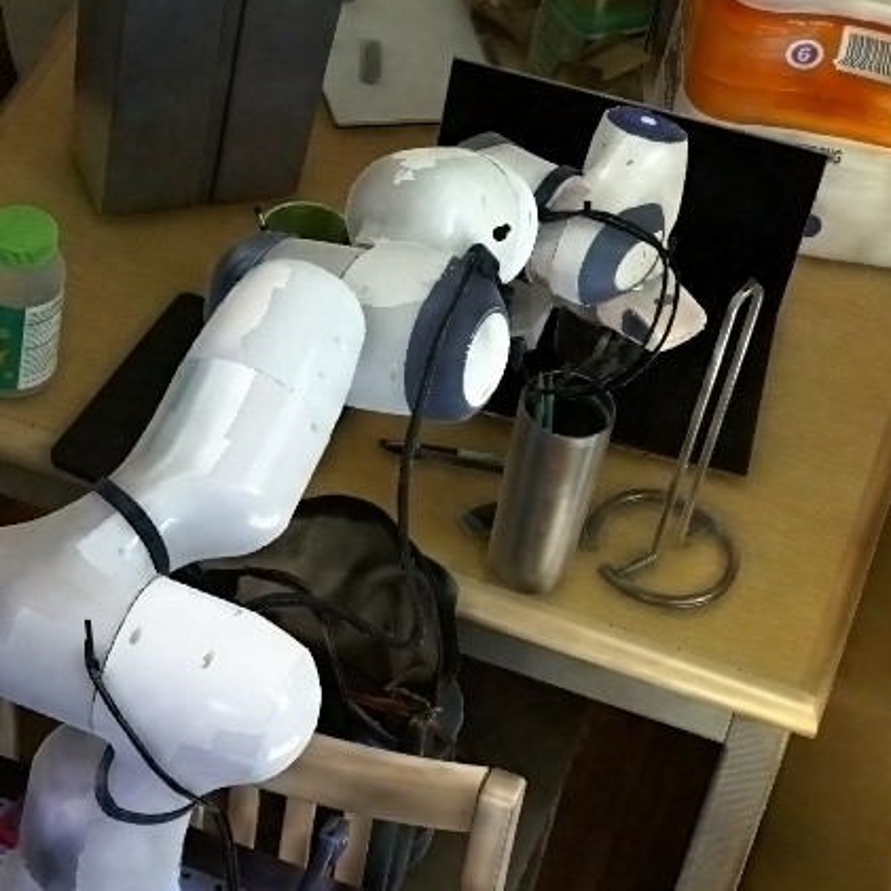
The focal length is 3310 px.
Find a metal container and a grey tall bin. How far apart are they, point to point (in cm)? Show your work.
Metal container: pixel (561, 458), depth ≈ 267.9 cm
Grey tall bin: pixel (231, 7), depth ≈ 290.0 cm
Gap in the image plane ≈ 49.0 cm
Depth gap = 290.0 − 267.9 = 22.1 cm
Straight-line distance = √(gap in the image plane² + depth gap²) = √(49.0² + 22.1²) = 53.8 cm
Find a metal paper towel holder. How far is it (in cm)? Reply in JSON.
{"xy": [593, 536], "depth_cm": 284.5}
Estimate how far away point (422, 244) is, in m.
2.333
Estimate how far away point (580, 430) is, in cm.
275.0
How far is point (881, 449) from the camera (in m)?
3.021
